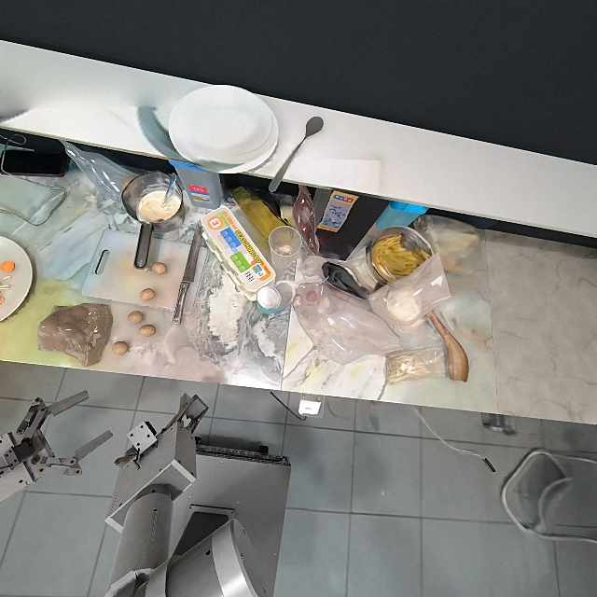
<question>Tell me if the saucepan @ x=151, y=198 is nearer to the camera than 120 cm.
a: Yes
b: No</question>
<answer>a</answer>
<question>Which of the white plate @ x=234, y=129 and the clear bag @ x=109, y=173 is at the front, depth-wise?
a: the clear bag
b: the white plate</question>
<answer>b</answer>
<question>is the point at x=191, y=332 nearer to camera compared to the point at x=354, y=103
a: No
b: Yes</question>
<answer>a</answer>
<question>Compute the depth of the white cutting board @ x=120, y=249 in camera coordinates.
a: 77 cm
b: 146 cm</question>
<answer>a</answer>
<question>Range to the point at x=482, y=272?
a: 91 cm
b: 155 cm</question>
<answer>a</answer>
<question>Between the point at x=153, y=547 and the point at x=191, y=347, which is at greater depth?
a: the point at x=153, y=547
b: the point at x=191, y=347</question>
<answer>b</answer>
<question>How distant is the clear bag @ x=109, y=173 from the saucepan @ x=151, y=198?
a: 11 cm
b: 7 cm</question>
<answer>a</answer>
